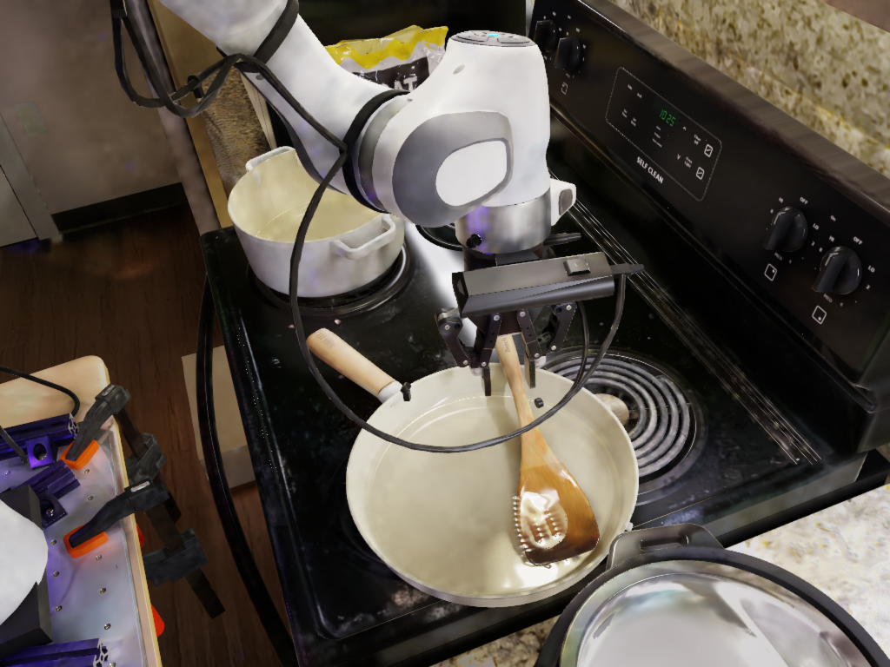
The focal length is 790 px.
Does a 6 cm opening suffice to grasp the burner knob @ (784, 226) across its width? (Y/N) Y
